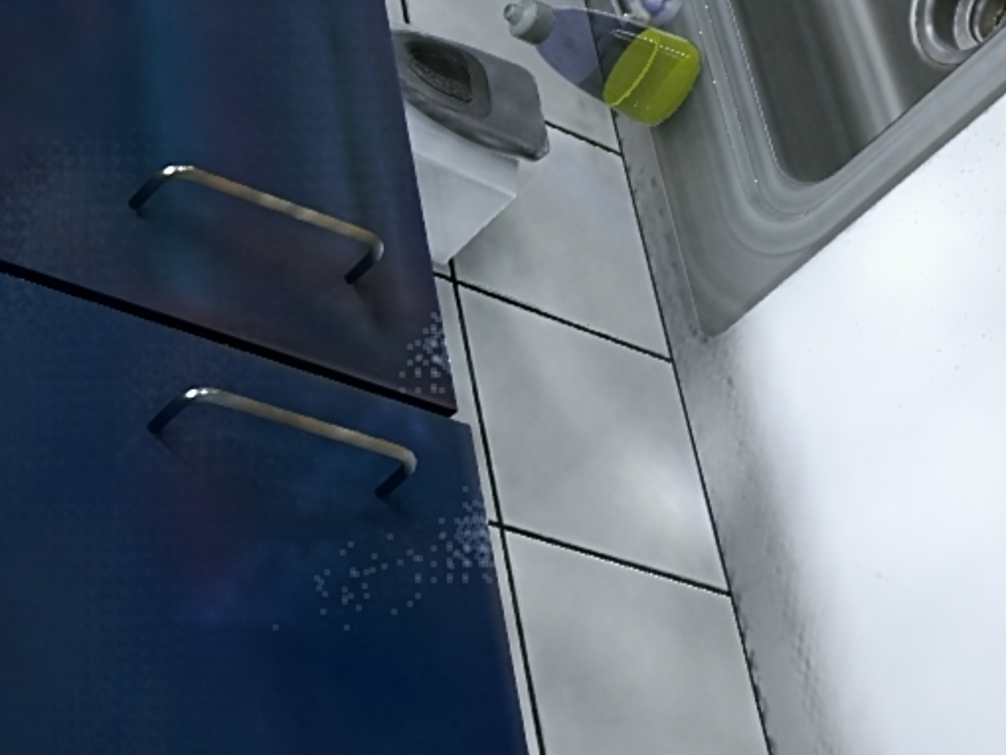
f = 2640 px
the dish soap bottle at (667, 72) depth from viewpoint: 1.99 m
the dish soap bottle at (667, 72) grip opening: 0.07 m
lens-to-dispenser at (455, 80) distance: 1.74 m
